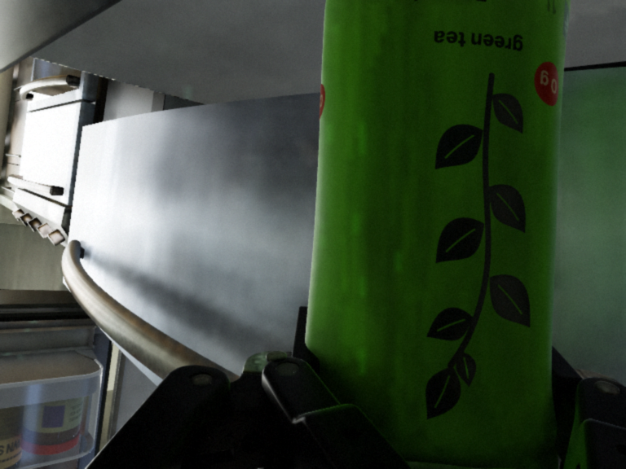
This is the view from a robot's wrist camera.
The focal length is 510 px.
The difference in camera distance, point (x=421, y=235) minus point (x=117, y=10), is -0.56 m.
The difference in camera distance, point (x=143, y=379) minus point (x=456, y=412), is 0.70 m.
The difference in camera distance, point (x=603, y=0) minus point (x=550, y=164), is 0.44 m.
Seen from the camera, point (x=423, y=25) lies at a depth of 0.11 m.
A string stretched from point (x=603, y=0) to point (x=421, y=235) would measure 0.59 m.
